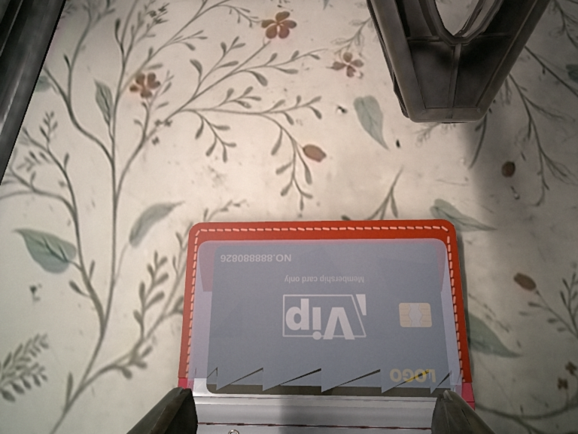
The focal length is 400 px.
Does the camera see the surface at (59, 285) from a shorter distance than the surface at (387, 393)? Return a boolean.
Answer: False
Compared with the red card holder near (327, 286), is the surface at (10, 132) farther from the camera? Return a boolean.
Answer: True
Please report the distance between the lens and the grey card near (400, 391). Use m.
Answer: About 0.138 metres.
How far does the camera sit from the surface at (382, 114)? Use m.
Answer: 0.190 metres.
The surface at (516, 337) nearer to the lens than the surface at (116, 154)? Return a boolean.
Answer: True
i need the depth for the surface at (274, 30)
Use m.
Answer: Roughly 0.216 metres from the viewpoint.
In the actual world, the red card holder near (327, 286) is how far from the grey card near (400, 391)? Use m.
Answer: About 0.043 metres, straight-line.
